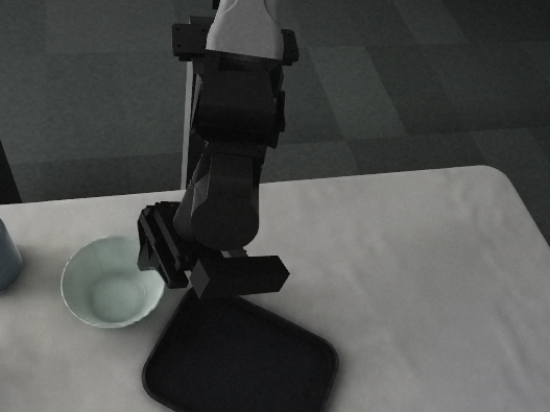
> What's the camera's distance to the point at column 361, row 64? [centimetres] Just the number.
218
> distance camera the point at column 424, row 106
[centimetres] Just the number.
209
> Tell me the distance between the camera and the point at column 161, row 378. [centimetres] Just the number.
62
